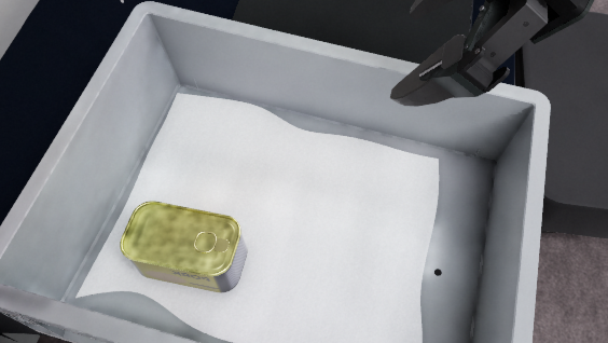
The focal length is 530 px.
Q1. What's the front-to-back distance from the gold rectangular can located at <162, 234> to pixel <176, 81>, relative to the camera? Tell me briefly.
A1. by 14 centimetres

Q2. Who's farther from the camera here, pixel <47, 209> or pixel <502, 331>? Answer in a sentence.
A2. I'd go with pixel <47, 209>.

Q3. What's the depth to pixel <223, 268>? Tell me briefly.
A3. 45 centimetres, roughly.

